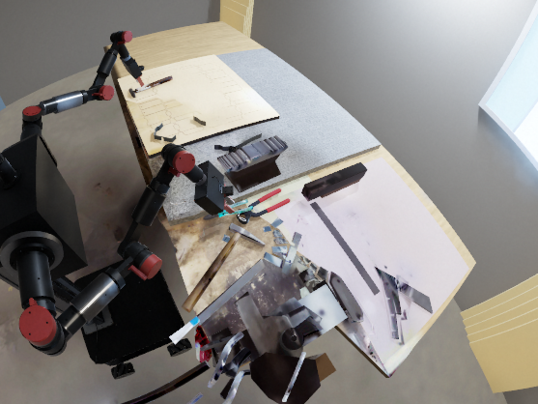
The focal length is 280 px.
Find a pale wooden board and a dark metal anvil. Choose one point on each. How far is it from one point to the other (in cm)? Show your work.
Pale wooden board: at (230, 104), depth ≈ 121.7 cm
Dark metal anvil: at (248, 175), depth ≈ 99.5 cm
Offset across the image ≈ 40.2 cm
Depth offset = 121.7 - 99.5 = 22.2 cm
Distance = √(offset across the image² + depth offset²) = √(40.2² + 22.2²) = 45.9 cm
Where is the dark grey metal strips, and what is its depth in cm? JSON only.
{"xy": [423, 302], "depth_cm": 83.3}
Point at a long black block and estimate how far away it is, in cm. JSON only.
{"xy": [325, 189], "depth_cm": 96.8}
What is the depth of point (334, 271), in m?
0.886
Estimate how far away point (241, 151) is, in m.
0.926
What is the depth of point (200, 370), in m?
0.581
